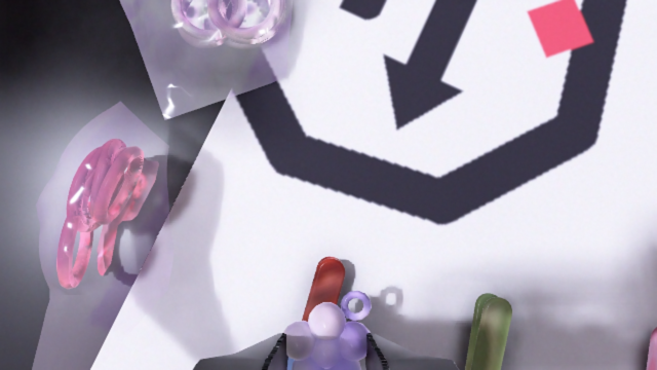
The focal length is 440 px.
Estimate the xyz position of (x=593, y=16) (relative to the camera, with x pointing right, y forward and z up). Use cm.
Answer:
(9.3, 15.3, 5.9)

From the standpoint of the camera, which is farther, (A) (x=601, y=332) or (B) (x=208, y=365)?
(A) (x=601, y=332)

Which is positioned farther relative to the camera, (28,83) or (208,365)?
(28,83)

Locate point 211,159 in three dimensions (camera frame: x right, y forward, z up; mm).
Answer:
(-38, 144, 8)

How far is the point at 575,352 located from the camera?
0.463ft

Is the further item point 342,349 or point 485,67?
point 485,67

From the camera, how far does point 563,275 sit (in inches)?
5.65

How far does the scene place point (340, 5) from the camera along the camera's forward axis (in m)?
0.15

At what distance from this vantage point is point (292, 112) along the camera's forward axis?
146 millimetres

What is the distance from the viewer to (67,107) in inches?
5.76

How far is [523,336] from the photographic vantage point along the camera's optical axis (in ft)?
0.46

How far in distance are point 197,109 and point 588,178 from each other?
134 millimetres

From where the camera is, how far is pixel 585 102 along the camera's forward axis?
150 millimetres

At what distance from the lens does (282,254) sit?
0.14 metres

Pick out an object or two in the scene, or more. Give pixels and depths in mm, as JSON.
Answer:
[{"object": "hair clip", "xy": [490, 347], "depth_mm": 132}]

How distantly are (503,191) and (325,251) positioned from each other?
2.46 inches

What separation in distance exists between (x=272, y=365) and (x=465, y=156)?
97 millimetres

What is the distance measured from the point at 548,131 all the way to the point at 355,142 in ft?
0.22
